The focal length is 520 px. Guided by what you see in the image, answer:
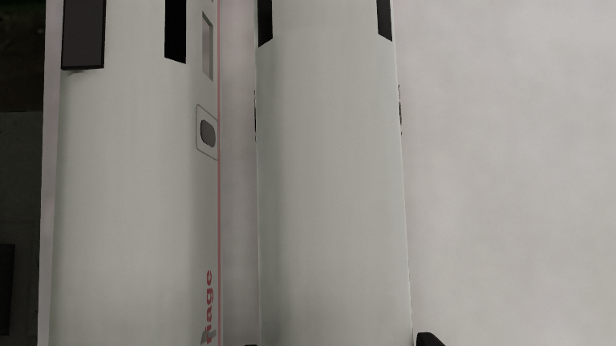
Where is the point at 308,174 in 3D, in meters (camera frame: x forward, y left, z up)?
(0.100, 0.000, 0.000)

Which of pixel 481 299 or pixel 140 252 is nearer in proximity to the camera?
pixel 140 252

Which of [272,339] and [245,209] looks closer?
[272,339]

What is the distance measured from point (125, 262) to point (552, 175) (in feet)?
0.367

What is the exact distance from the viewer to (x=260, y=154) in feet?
0.358

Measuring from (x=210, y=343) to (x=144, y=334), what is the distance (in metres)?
0.023

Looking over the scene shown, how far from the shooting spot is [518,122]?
0.145m

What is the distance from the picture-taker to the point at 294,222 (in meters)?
0.100

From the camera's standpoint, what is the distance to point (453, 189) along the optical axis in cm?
14.3

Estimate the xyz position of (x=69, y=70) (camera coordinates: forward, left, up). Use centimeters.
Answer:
(11.1, 5.1, 2.2)

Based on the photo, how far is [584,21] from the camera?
0.488 feet

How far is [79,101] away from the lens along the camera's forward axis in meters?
0.110

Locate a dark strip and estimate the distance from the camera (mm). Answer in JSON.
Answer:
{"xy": [86, 37], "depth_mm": 111}

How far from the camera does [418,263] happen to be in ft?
0.460

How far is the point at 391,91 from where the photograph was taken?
10.9 centimetres

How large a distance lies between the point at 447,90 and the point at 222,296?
8.4 cm

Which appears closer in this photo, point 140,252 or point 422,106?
point 140,252

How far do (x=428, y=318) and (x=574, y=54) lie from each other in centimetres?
8.5
